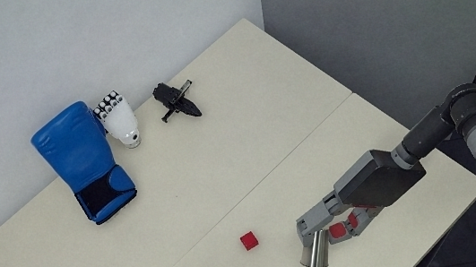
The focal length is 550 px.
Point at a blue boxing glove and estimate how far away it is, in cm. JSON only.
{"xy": [69, 149], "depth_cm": 125.1}
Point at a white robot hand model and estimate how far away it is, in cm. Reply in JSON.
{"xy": [117, 122], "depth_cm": 134.1}
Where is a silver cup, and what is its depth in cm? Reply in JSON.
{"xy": [318, 248], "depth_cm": 113.1}
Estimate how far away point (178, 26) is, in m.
1.42
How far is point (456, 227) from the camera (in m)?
2.04
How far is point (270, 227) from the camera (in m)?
1.30
